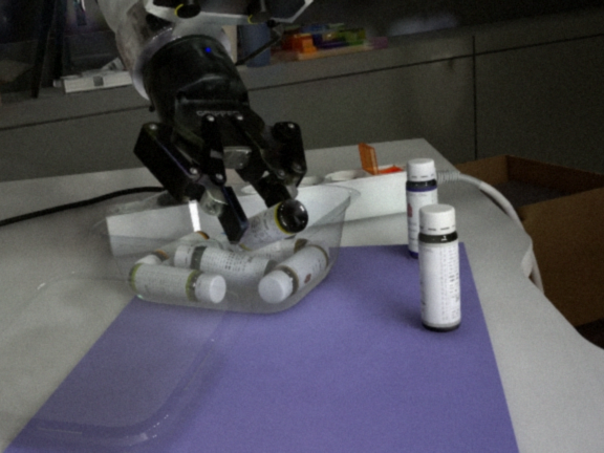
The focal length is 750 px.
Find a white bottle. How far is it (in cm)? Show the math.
Pixel: (443, 288)
Edge pixels: (437, 234), (441, 332)
Apparent size = sqrt((441 - 437)^2 + (332 - 234)^2) = 98 px
Actual size: about 6.3 cm
Distance = focal length * actual size / apparent size = 750 * 6.3 / 98 = 48.2 cm
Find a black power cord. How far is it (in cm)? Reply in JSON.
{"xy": [22, 218], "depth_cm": 88.5}
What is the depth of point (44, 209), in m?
0.936
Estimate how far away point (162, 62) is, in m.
0.590
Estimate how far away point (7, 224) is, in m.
0.881
